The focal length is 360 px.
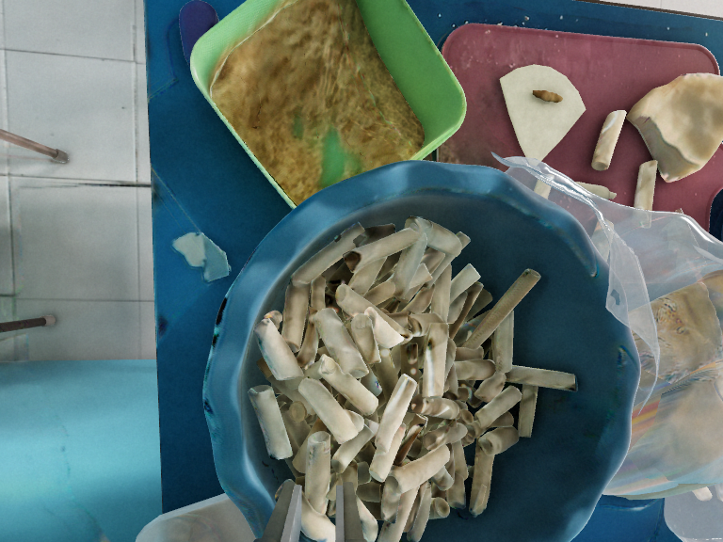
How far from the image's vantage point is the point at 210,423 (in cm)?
16.9

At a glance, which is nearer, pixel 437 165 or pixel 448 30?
pixel 437 165

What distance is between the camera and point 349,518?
0.419ft

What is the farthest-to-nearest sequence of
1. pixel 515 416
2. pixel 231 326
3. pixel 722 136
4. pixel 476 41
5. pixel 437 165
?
pixel 722 136, pixel 476 41, pixel 515 416, pixel 437 165, pixel 231 326

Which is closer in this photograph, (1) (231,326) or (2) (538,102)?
(1) (231,326)

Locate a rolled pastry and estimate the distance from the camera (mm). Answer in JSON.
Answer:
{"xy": [322, 447], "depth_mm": 176}

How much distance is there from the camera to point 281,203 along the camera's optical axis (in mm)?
267

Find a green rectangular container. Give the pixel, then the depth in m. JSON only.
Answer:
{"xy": [401, 30], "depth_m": 0.234}

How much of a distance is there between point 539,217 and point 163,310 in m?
0.246

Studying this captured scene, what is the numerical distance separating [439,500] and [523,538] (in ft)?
0.170

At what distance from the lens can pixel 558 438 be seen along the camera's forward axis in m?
0.240

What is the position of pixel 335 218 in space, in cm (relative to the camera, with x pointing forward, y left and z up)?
(17.6, 1.3, 2.5)

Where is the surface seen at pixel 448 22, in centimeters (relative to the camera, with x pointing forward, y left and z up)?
(29.2, -6.3, 18.6)

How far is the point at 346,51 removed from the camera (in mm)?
255

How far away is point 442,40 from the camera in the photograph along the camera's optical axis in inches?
11.47

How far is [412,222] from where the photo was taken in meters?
0.199

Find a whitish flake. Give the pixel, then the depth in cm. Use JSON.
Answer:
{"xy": [216, 266], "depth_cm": 25.6}

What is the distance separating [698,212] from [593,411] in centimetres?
22.4

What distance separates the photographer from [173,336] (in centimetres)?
25.2

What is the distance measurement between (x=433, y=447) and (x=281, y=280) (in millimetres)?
128
